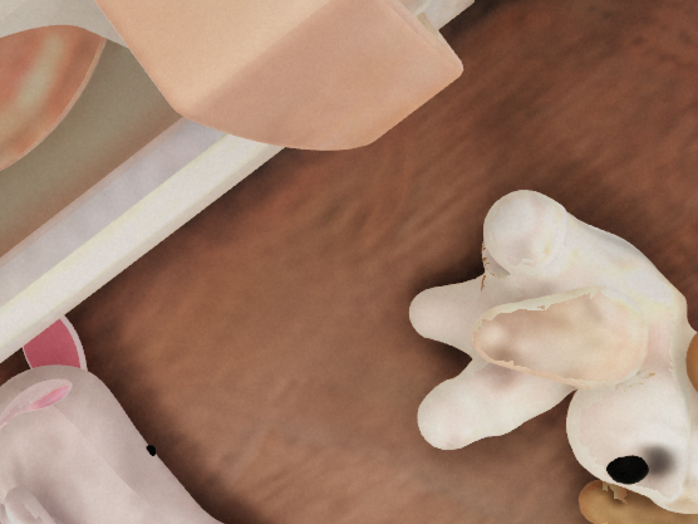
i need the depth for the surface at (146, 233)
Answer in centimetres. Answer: 19.0 centimetres.
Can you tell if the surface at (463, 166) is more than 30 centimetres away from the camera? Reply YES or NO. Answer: NO.
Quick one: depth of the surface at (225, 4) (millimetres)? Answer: 85 millimetres.
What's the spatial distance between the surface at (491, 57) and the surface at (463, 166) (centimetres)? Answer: 2.2 centimetres.
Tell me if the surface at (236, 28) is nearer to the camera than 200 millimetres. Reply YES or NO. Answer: YES.
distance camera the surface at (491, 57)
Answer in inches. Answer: 8.1 inches.
